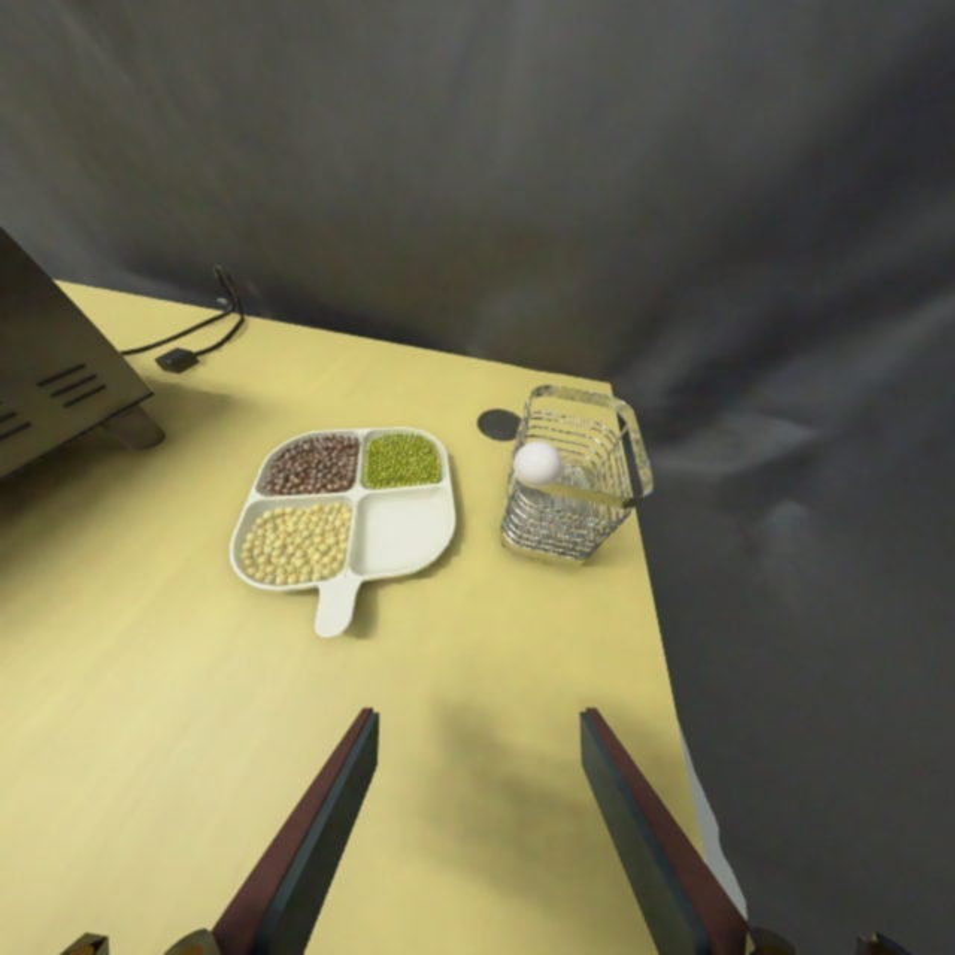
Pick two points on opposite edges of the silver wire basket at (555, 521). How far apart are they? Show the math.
Actual span: about 13.9 cm
Opposite edges: (564, 565), (596, 393)
Apparent span = sqrt((596 - 564)^2 + (565 - 393)^2) = 175 px
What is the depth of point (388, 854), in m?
0.13
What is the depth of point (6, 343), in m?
0.18
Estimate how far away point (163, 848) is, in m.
0.13
